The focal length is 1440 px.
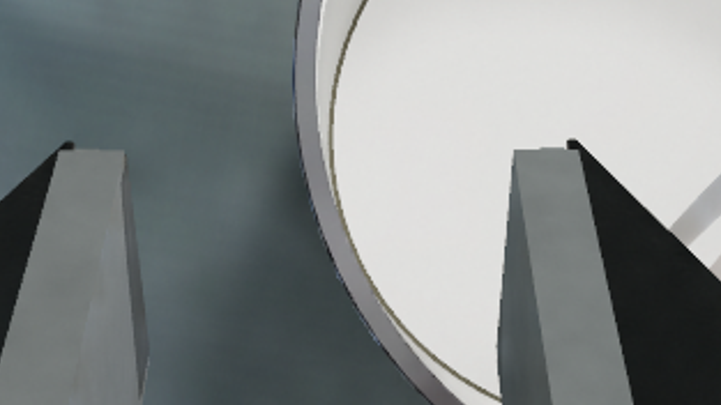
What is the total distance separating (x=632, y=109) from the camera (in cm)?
24.5

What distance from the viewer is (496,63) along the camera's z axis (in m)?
0.245

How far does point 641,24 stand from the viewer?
246 millimetres

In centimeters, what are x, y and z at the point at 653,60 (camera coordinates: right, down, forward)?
(5.0, -2.4, 24.6)

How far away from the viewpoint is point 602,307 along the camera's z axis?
11.5 cm

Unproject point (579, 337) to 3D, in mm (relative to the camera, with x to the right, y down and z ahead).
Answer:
(17, 11, 113)

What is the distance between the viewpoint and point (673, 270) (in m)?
0.120

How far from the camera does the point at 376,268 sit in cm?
24.4

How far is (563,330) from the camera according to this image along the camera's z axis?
0.113 meters

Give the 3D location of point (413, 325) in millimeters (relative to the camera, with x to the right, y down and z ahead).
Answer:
(9, 21, 244)

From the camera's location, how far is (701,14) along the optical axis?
0.807 ft

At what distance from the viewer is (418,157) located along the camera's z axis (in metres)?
0.245
